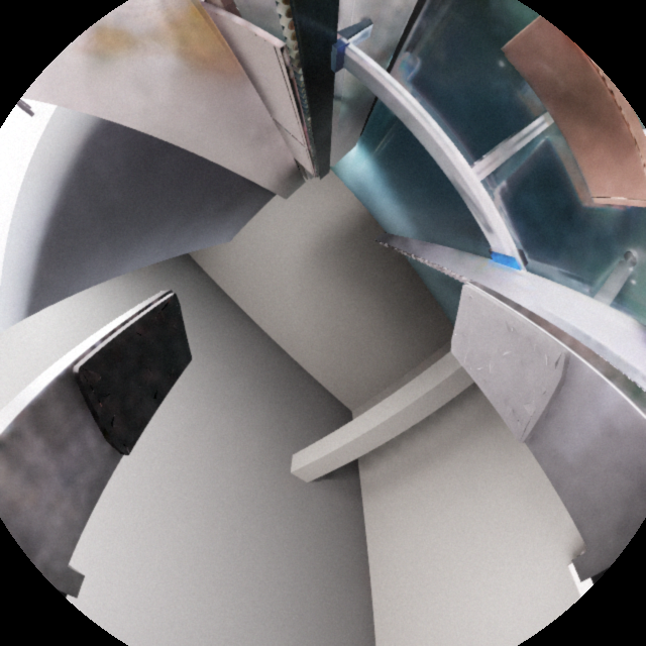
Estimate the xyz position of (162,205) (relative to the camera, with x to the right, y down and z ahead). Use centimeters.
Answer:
(-86.8, -63.4, 111.5)

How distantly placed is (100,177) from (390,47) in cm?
144.7

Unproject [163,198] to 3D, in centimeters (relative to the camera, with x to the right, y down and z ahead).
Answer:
(-83.3, -64.9, 106.6)

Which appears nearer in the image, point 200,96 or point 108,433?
point 108,433

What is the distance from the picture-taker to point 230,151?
997mm

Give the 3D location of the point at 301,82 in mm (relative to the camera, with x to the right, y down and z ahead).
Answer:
(-57, -636, 476)

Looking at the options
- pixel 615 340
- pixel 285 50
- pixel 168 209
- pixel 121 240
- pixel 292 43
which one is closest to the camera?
pixel 615 340

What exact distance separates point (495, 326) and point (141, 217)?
4.857 feet

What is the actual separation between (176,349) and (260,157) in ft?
5.416

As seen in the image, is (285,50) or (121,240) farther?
(121,240)

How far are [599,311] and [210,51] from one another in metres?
1.055

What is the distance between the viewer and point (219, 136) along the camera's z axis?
2.660 feet

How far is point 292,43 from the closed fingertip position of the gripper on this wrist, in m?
0.602

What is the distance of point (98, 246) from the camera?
2.812ft

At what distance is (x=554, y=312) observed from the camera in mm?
372

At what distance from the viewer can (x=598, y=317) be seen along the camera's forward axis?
0.276m

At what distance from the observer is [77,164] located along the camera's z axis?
0.420 metres

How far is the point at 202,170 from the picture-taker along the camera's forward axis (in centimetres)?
115.6

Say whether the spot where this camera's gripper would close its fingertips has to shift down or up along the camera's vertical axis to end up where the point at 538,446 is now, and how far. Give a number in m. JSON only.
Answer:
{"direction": "down", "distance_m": 0.027}

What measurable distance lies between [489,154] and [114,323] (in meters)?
0.781

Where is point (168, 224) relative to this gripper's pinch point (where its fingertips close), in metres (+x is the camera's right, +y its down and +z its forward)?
(-0.981, -0.624, 1.287)

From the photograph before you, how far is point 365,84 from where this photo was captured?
46.6cm

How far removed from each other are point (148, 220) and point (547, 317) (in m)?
1.670

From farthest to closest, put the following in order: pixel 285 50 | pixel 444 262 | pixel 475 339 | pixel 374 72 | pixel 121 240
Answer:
pixel 121 240 > pixel 444 262 > pixel 374 72 > pixel 285 50 > pixel 475 339

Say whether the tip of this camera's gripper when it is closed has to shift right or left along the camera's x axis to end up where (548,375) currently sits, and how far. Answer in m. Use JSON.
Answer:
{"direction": "right", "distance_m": 0.045}

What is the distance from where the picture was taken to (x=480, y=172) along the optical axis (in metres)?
0.498
